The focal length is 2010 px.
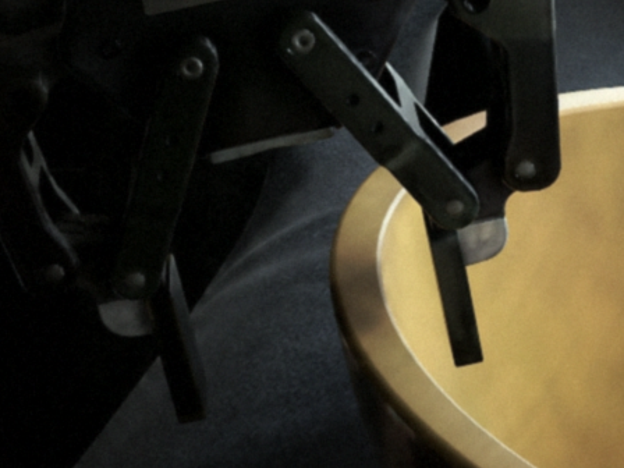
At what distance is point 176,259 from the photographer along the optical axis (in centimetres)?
108.7

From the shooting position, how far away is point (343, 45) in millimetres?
448

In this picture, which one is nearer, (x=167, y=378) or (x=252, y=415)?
(x=167, y=378)

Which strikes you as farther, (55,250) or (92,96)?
(92,96)

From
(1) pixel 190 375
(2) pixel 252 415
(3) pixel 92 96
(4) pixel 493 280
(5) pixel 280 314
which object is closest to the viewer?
(1) pixel 190 375

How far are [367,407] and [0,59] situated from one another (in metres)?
0.115

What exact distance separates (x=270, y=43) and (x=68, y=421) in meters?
0.916

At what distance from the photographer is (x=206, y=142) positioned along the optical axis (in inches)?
18.06

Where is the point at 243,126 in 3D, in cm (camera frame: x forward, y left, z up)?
(45.7, 1.6, 2.5)

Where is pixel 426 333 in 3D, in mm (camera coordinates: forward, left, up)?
(544, -31, -27)

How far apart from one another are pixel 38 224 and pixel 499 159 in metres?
0.108

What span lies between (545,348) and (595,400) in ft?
0.084

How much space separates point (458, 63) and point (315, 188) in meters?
0.289

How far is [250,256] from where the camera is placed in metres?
0.880

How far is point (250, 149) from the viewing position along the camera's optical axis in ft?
1.512

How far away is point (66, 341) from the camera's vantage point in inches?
56.23

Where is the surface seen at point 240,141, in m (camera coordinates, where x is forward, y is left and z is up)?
(0.459, 0.016, 0.021)

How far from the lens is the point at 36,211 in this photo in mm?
462

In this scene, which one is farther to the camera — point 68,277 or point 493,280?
point 493,280

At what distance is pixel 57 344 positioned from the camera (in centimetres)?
142.4

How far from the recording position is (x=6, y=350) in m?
1.414

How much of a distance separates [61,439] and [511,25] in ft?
2.991

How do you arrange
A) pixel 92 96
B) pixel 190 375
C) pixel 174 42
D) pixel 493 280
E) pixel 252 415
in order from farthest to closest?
1. pixel 92 96
2. pixel 252 415
3. pixel 493 280
4. pixel 190 375
5. pixel 174 42
